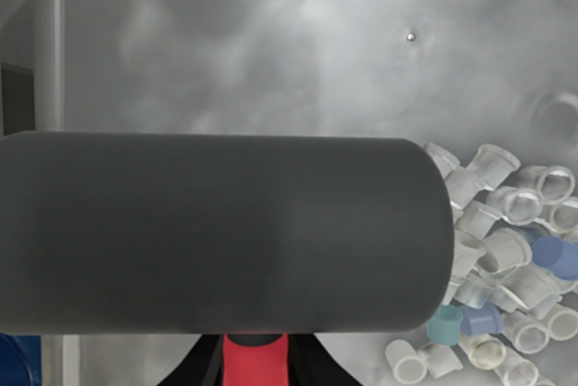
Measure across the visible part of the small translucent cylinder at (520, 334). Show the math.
Actual span ≈ 1.9 cm
Opposite edges: (514, 346), (529, 318)
Span in pixels = √((529 - 514)² + (346 - 318)²) = 32 px
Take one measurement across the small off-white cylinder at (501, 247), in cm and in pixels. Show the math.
Actual span ≈ 2.0 cm
Opposite edges: (496, 230), (507, 268)
Span in pixels = √((507 - 496)² + (268 - 230)²) = 40 px
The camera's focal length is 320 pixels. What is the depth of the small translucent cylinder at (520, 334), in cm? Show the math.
Distance = focal length · actual span / span in pixels = 320 · 1.9 / 32 = 19.0 cm
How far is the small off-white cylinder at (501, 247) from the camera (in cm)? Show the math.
Distance = focal length · actual span / span in pixels = 320 · 2.0 / 40 = 16.0 cm
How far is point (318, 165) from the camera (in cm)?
6.9
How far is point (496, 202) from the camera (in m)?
0.17
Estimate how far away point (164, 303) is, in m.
0.07
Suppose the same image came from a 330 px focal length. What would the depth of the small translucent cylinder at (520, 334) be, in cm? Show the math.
Distance = focal length · actual span / span in pixels = 330 · 1.9 / 32 = 19.6 cm
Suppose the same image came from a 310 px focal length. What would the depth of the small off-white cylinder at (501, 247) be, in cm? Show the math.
Distance = focal length · actual span / span in pixels = 310 · 2.0 / 40 = 15.5 cm
